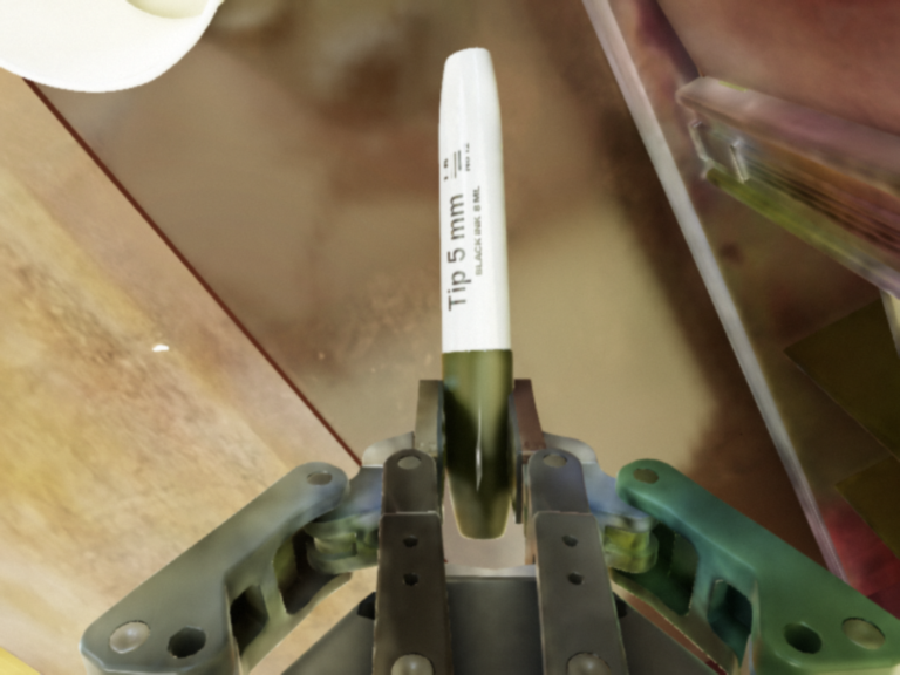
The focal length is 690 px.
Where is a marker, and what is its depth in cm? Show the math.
Position in the image: (464, 315)
Opposite edges: (471, 48), (476, 350)
Size in pixels = √((476 − 471)² + (350 − 48)²) = 302 px
Physical size ≈ 8.5 cm
Depth = focal length × physical size / size in pixels = 690 × 8.5 / 302 = 19.4 cm
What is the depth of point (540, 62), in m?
0.310
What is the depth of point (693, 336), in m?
0.388
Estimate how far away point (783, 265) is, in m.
0.367
